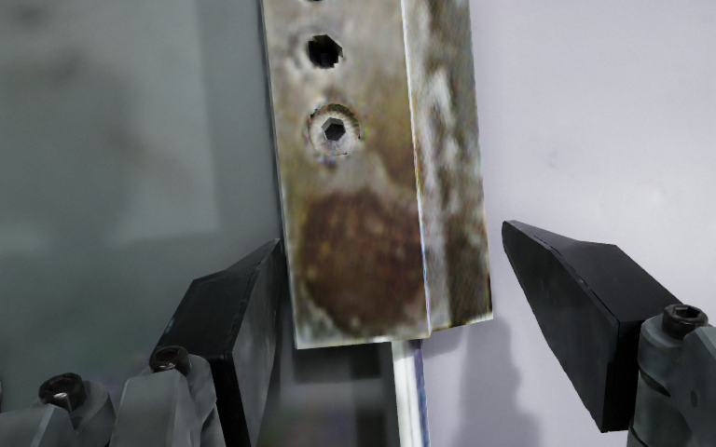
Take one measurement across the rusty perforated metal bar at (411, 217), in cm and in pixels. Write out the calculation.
Actual span ~ 4.6 cm
Opposite edges: (283, 228), (485, 212)
Apparent span = sqrt((485 - 283)**2 + (228 - 212)**2) = 203 px
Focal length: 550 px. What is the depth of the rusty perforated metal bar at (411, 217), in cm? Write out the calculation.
Distance from the camera = focal length * actual span / apparent span = 550 * 4.6 / 203 = 12.5 cm
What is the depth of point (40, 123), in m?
0.153
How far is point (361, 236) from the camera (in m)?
0.115
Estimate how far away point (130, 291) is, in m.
0.156
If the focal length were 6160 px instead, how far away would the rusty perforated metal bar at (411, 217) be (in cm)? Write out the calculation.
Distance from the camera = focal length * actual span / apparent span = 6160 * 4.6 / 203 = 139.6 cm
